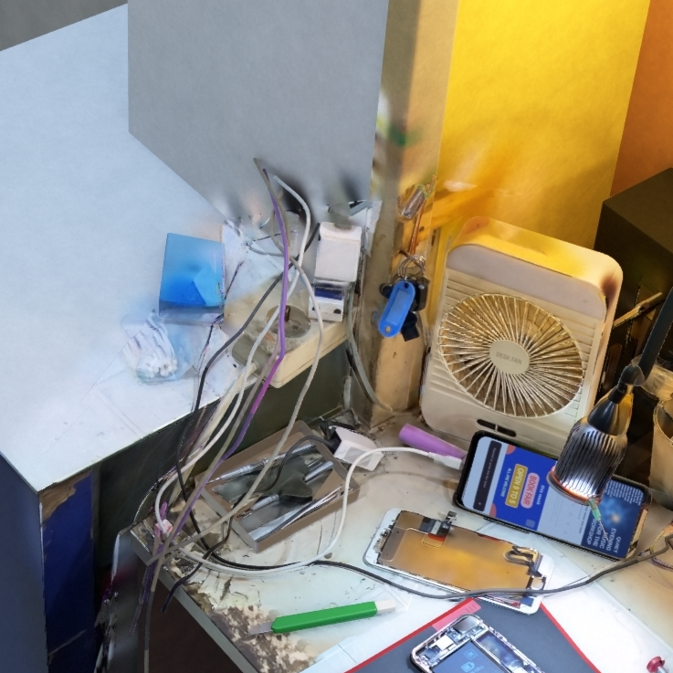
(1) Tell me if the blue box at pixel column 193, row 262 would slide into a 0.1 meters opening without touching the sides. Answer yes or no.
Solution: Yes.
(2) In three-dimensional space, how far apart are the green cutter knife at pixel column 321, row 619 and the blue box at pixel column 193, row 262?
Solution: 0.38 meters.
